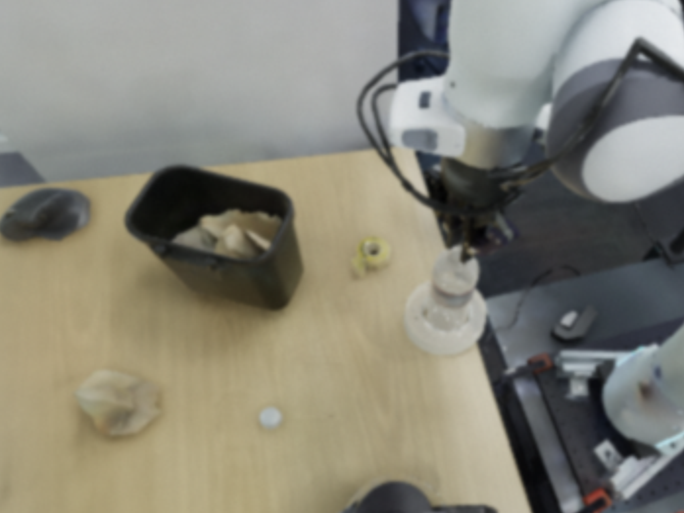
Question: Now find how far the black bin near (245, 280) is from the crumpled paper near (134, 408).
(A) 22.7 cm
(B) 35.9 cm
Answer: A

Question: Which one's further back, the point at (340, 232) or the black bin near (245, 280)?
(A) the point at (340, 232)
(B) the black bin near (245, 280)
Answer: A

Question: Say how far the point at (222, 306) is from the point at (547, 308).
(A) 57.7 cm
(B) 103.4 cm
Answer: A

